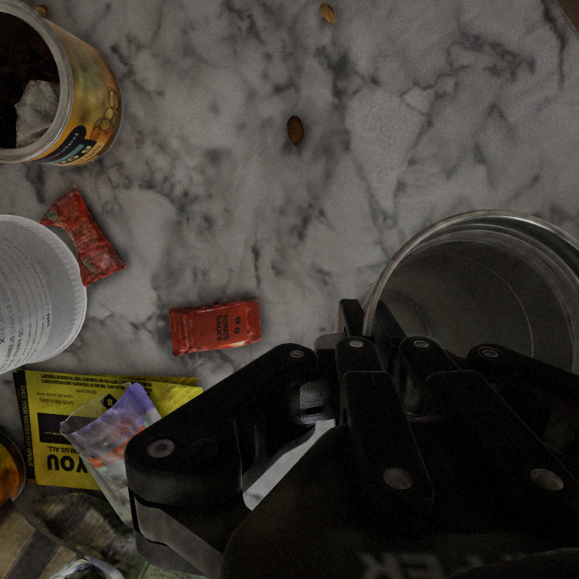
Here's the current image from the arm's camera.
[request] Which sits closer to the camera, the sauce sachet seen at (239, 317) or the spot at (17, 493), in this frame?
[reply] sauce sachet seen at (239, 317)
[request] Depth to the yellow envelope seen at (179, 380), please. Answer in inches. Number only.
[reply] 12.9
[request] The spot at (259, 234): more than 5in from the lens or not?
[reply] Yes.
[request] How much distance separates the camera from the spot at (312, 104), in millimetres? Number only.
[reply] 276
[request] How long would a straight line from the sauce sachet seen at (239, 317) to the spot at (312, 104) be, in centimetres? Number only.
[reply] 15.2
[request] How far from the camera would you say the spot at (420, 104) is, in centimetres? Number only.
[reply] 26.9
